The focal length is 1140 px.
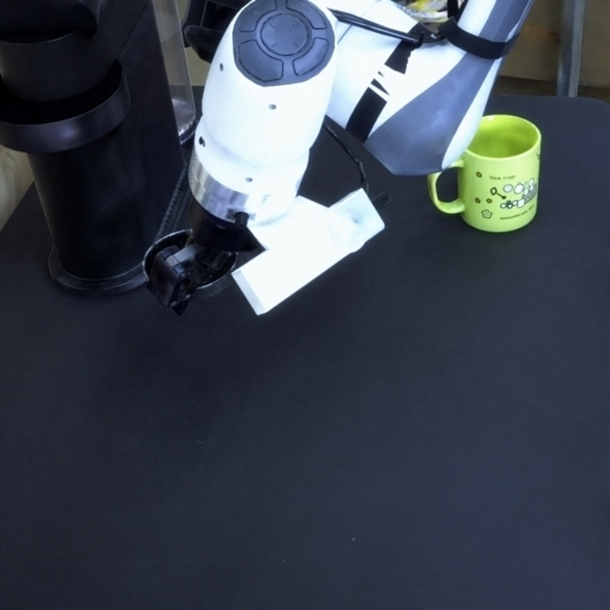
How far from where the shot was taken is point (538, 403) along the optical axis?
1032mm

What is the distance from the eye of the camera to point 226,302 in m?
1.178

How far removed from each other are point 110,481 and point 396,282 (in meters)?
0.362

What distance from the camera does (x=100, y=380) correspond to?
1.109m

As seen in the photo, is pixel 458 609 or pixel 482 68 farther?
pixel 458 609

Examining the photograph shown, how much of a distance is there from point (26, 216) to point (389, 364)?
0.497 metres

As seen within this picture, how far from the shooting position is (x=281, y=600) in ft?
2.959

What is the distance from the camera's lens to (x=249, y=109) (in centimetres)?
77.0

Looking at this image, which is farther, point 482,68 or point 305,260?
point 305,260

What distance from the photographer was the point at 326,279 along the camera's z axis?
46.84 inches

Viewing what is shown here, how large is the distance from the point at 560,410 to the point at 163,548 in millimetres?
372

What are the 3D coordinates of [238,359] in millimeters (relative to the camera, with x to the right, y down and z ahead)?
(-65, 53, 1113)

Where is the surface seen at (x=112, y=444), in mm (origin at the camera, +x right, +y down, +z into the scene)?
(-177, 128, 1045)

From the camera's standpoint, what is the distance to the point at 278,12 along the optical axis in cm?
76.5

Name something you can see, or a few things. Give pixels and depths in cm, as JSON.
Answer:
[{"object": "yellow green mug", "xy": [501, 170], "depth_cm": 116.6}]

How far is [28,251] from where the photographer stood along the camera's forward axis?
127.5 cm

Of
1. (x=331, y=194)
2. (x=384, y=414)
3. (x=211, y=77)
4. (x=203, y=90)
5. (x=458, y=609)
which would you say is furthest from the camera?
(x=203, y=90)

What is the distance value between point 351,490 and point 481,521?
0.114m
